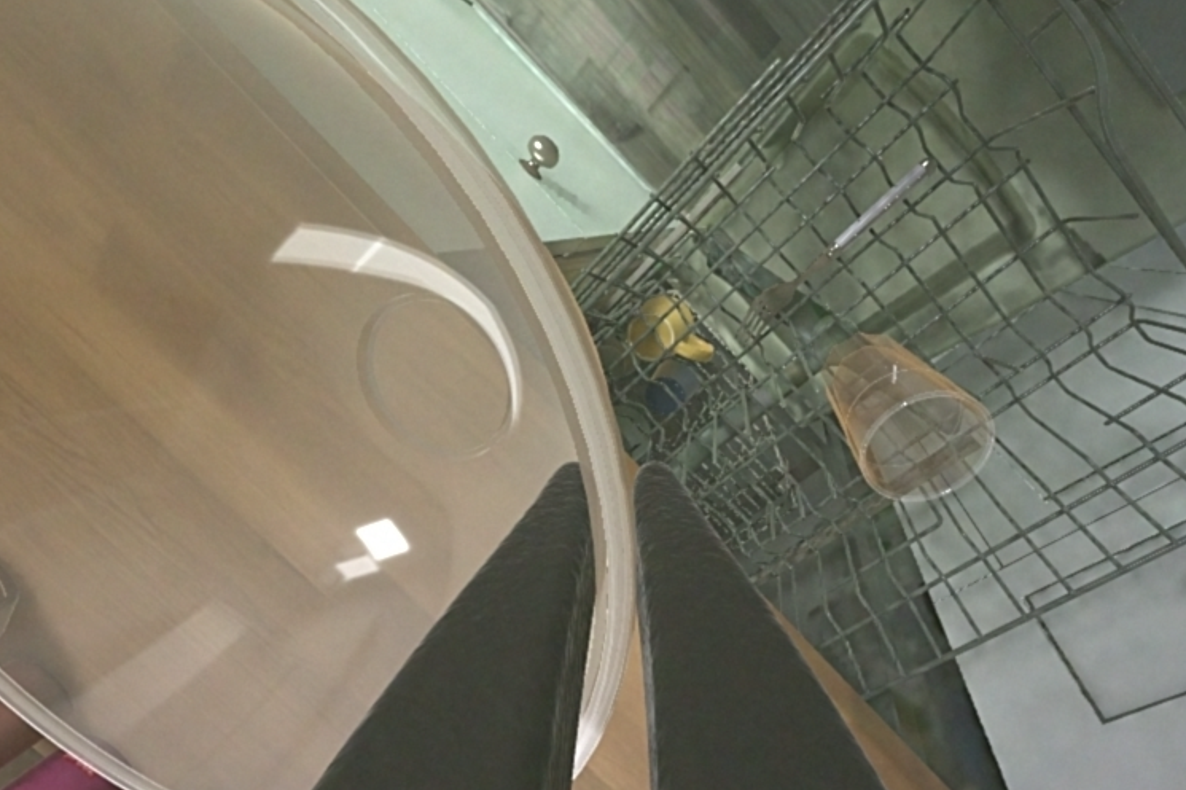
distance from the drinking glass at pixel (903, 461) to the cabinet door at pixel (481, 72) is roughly 0.639 metres
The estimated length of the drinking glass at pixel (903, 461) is 0.144 metres.
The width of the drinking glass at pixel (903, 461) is 0.084 metres.
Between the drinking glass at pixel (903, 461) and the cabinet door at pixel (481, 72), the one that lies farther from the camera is the cabinet door.
